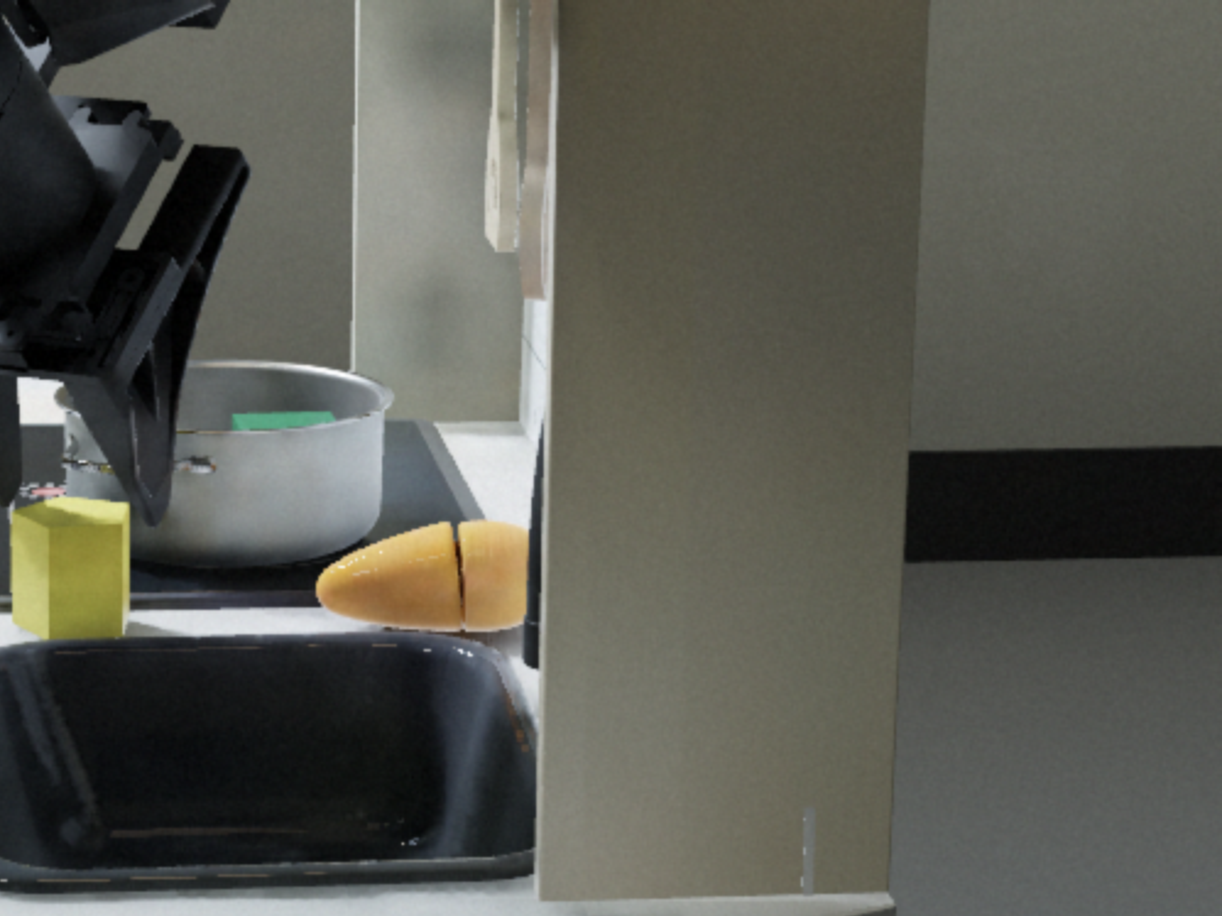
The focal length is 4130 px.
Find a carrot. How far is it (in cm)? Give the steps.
Pixel: (417, 596)
Edge pixels: (389, 538), (389, 626)
Span in pixels = 626 - 538 = 88 px
Physical span ≈ 2.9 cm
Distance = focal length × physical span / span in pixels = 4130 × 2.9 / 88 = 136.1 cm
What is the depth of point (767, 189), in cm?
107.6
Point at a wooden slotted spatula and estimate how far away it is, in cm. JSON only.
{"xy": [503, 216], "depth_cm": 158.7}
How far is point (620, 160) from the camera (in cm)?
106.9
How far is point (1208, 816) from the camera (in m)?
2.989
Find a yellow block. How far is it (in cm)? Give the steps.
Pixel: (55, 576)
Edge pixels: (12, 568), (129, 568)
Span in pixels = 129 - 12 = 117 px
Physical span ≈ 4.0 cm
Distance = focal length × physical span / span in pixels = 4130 × 4.0 / 117 = 141.2 cm
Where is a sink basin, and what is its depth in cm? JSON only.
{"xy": [216, 789], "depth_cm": 135.2}
